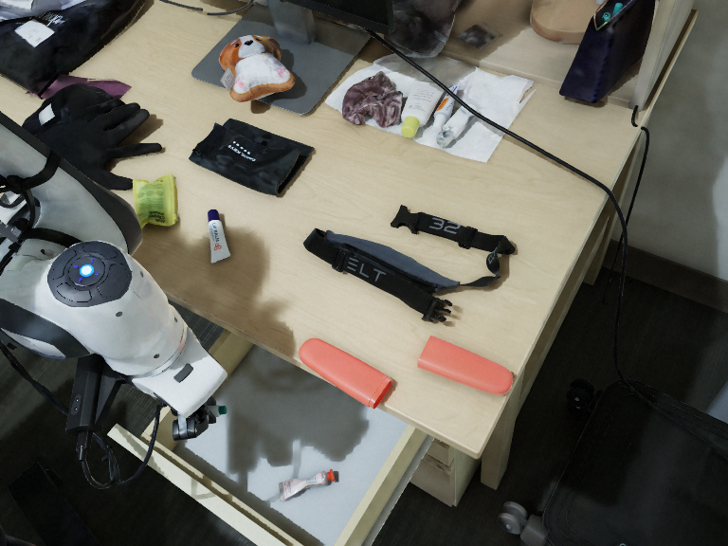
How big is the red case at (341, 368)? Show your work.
Real span: about 12.0 cm
Opposite edges: (302, 344), (384, 395)
Span in pixels = sqrt((384 - 302)^2 + (395 - 344)^2) = 97 px
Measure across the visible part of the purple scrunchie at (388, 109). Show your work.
Real span: about 9.0 cm
Opposite edges: (345, 95), (401, 101)
Span in pixels = sqrt((401 - 345)^2 + (101 - 95)^2) = 56 px
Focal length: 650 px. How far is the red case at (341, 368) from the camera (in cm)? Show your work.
Depth = focal length * real span / span in pixels = 650 * 12.0 / 97 = 80.4 cm
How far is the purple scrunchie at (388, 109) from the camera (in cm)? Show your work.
Depth = focal length * real span / span in pixels = 650 * 9.0 / 56 = 104.5 cm
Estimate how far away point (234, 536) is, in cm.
144.8
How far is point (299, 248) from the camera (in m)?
0.898
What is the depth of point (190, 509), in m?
1.494
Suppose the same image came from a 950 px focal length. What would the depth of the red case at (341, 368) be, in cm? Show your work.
Depth = focal length * real span / span in pixels = 950 * 12.0 / 97 = 117.5 cm
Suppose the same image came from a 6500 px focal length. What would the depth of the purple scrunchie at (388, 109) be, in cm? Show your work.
Depth = focal length * real span / span in pixels = 6500 * 9.0 / 56 = 1044.6 cm
